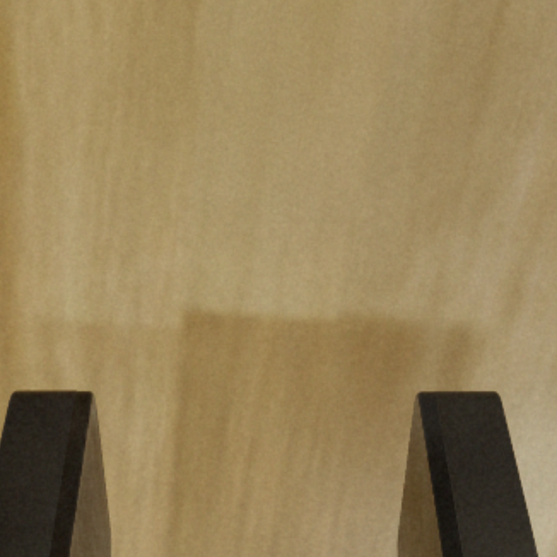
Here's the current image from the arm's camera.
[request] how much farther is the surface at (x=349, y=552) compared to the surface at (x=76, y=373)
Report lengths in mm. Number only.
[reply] 34
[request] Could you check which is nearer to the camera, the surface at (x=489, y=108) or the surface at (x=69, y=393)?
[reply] surface at (x=69, y=393)
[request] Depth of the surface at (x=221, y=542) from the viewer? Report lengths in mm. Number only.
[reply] 229
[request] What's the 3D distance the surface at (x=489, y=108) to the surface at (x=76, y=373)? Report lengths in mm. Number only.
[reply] 84
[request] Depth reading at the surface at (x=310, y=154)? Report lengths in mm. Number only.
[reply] 172
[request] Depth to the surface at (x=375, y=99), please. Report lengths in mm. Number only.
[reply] 167
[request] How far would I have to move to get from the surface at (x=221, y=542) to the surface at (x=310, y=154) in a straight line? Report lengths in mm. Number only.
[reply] 93
